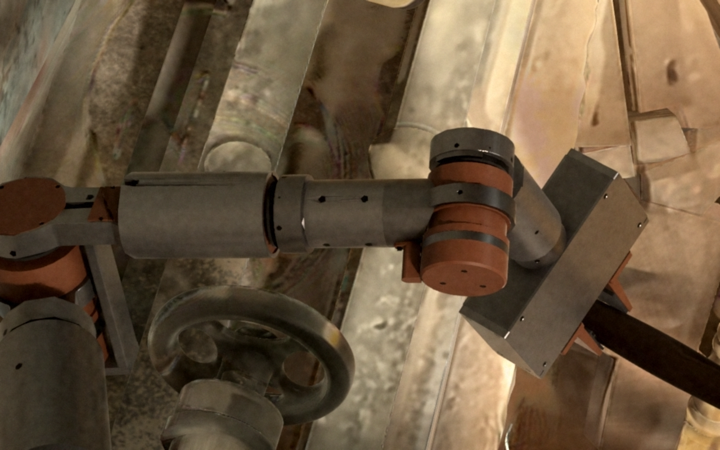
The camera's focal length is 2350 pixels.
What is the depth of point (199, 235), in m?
1.539
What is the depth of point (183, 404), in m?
1.684
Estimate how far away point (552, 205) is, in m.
1.625
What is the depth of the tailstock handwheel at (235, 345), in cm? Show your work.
Physical size ≈ 15.3 cm
Edges: (153, 320), (353, 381)
Apparent size = sqrt((353 - 153)^2 + (381 - 320)^2) = 209 px
Distance = focal length * physical size / apparent size = 2350 * 15.3 / 209 = 172.0 cm
